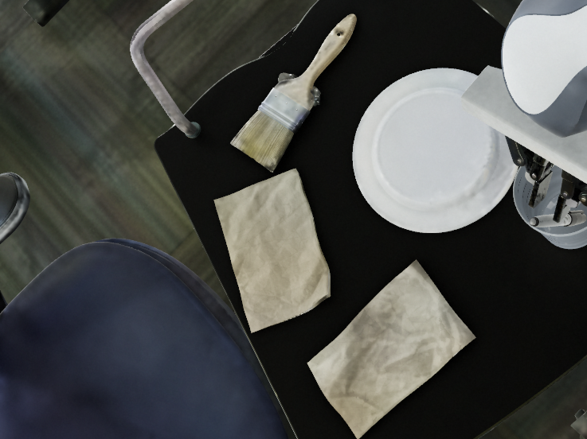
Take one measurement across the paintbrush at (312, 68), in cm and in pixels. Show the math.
True span ~ 20.2 cm
Endpoints: (251, 157), (350, 14)
Span in the image = sqrt((350 - 251)**2 + (157 - 14)**2) = 174 px
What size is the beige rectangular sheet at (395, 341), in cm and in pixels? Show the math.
True span ~ 16.4 cm
Endpoints: (328, 400), (445, 299)
Span in the image = sqrt((445 - 328)**2 + (400 - 299)**2) = 155 px
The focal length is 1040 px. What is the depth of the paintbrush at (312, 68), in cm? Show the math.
Distance = focal length * true span / span in the image = 1040 * 20.2 / 174 = 120.7 cm
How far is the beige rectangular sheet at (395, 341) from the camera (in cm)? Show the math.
Distance = focal length * true span / span in the image = 1040 * 16.4 / 155 = 110.0 cm
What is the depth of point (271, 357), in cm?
114.9
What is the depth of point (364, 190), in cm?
116.0
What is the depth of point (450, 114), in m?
1.14
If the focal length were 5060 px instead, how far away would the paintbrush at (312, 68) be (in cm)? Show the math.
Distance = focal length * true span / span in the image = 5060 * 20.2 / 174 = 587.4 cm
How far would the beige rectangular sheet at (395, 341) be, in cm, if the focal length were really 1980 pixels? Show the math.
Distance = focal length * true span / span in the image = 1980 * 16.4 / 155 = 209.5 cm
